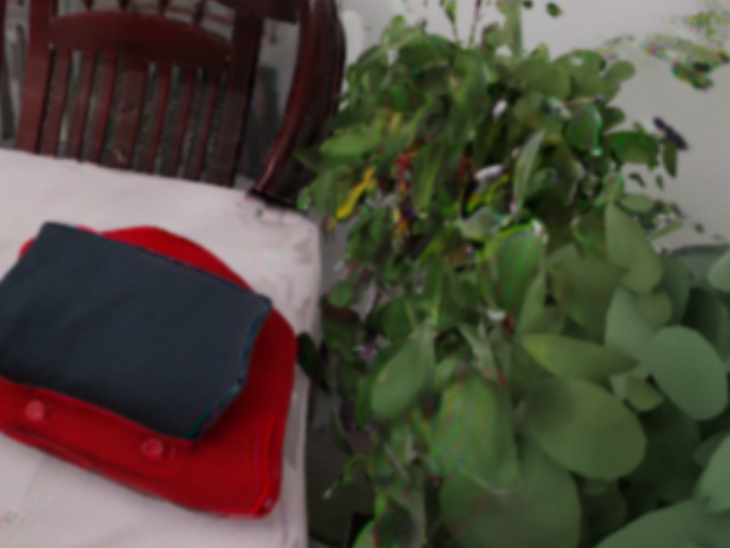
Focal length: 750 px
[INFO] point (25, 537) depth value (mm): 660
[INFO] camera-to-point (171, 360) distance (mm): 714
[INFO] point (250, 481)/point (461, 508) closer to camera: point (461, 508)
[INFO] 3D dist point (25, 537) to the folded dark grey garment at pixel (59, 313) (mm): 233
